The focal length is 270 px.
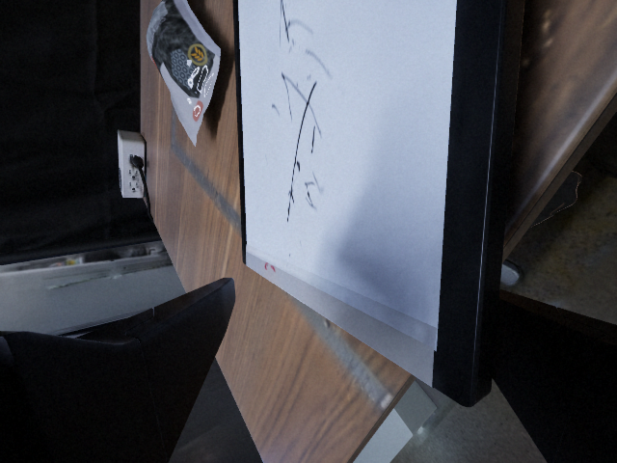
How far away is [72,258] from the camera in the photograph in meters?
1.327

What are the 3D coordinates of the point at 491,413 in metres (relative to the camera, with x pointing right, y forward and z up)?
(0.617, 0.899, -0.613)

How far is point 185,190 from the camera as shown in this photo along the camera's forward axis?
408 millimetres

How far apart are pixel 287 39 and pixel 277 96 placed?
31 millimetres

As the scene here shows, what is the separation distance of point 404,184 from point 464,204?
2.2 cm

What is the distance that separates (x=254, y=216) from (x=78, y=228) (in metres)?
0.647

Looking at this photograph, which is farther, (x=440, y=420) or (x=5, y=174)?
(x=440, y=420)

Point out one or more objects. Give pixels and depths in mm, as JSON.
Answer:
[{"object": "package", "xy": [188, 87], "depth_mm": 271}, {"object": "small whiteboard", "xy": [414, 125], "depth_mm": 87}]

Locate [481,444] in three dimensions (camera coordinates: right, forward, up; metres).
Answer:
(0.605, 0.931, -0.743)

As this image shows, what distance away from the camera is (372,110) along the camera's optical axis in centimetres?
10.2

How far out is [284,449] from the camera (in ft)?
0.817

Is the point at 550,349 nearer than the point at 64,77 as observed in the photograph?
Yes

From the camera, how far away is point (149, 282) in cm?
165.0

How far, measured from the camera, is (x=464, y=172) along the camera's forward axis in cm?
7.3

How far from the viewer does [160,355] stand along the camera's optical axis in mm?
64

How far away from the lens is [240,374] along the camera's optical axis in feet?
1.021

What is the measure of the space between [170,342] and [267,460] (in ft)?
0.977

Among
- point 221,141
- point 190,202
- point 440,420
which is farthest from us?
point 440,420
